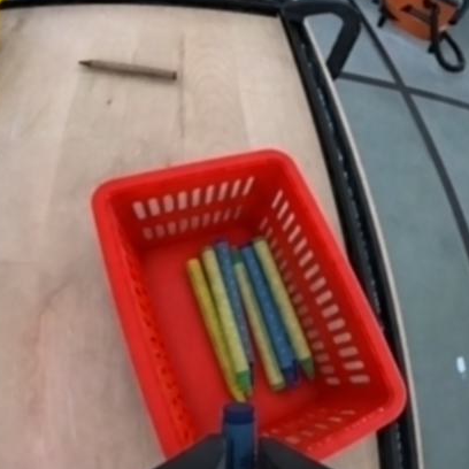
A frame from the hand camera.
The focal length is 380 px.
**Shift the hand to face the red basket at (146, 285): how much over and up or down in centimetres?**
4.9 cm to the left, 3.6 cm up

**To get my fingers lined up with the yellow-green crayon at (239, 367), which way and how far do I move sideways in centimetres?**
0.6 cm to the right

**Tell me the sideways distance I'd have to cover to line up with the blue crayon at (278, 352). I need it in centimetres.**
2.8 cm to the right

